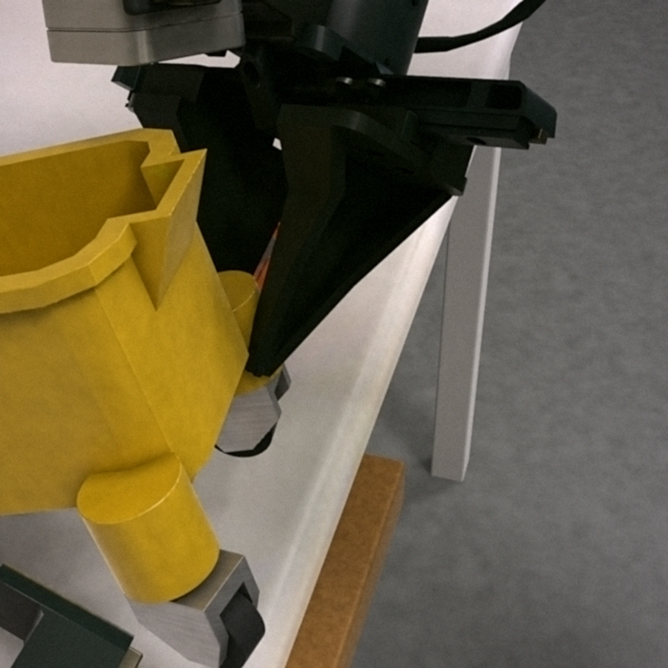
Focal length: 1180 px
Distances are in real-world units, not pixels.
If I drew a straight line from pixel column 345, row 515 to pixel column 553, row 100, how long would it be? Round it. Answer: It's about 67 in.
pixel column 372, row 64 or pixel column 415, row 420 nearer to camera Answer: Pixel column 372, row 64 sits closer.
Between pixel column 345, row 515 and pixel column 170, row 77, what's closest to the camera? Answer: It looks like pixel column 170, row 77 is nearer.
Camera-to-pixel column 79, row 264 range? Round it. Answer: Somewhere near 11 in.
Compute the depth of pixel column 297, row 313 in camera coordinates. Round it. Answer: 14 in from the camera.
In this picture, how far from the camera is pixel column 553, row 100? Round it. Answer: It's roughly 81 in from the lens.
